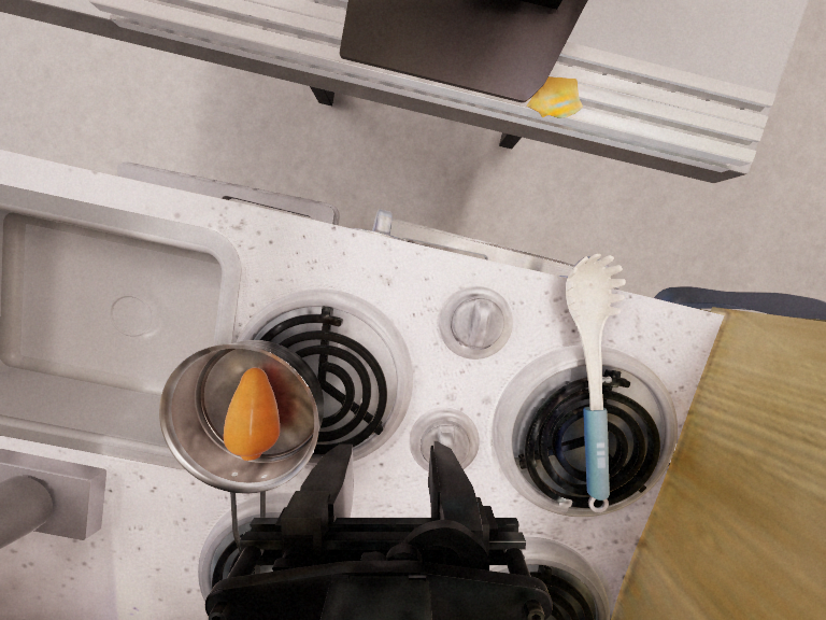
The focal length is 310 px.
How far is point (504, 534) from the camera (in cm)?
10.8
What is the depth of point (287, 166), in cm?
78.7
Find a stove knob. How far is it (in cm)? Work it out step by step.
Pixel: (480, 319)
Edges: (455, 310), (501, 333)
Span in the image = √((501 − 455)² + (333 − 310)²) = 51 px
Real span ≈ 3.6 cm
Depth = focal length × real span / span in the image = 310 × 3.6 / 51 = 21.9 cm
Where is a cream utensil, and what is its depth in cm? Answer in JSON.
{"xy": [593, 311], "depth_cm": 22.0}
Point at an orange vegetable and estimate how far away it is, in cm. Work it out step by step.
Pixel: (244, 435)
Edges: (251, 368), (251, 459)
Span in the image = 459 − 368 = 91 px
Real span ≈ 5.7 cm
Depth = focal length × real span / span in the image = 310 × 5.7 / 91 = 19.4 cm
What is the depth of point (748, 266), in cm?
82.6
